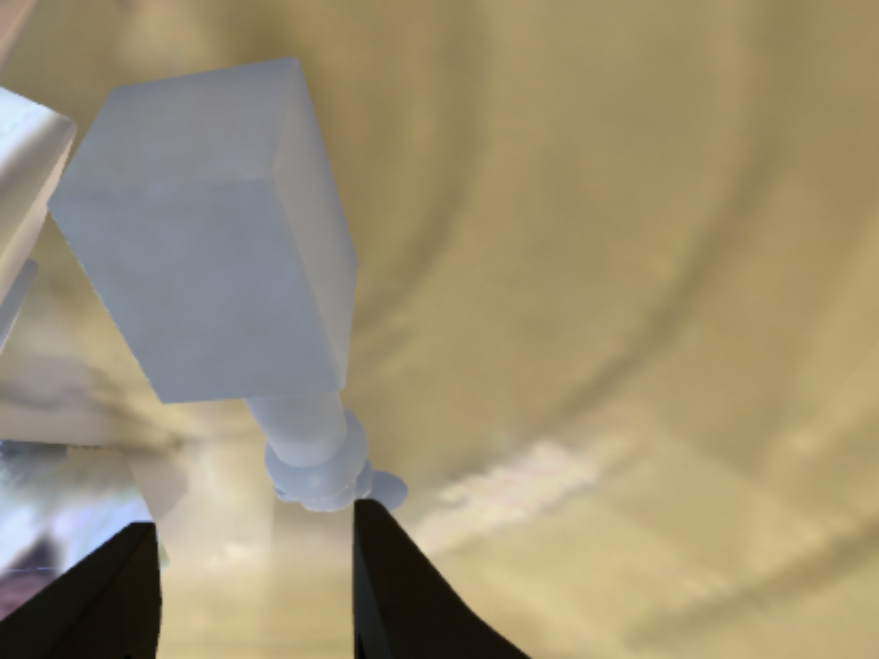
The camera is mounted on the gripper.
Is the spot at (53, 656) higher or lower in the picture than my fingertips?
Lower.

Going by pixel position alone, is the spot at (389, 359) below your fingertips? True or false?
False.

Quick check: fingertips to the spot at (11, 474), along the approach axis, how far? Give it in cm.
2 cm.

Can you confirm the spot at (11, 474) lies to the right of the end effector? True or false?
False.

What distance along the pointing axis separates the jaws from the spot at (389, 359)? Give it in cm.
3 cm.

